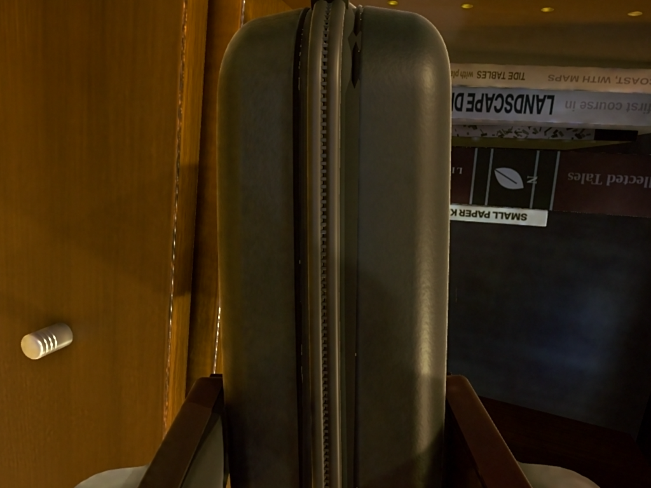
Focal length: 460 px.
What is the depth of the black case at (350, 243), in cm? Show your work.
True size ≈ 3.9 cm
Opposite edges: (218, 243), (448, 243)
Size in the image = 448 - 218 = 230 px
Depth = focal length * true size / size in the image = 460 * 3.9 / 230 = 7.8 cm
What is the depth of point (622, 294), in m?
0.49
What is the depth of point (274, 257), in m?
0.08
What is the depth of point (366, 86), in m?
0.07
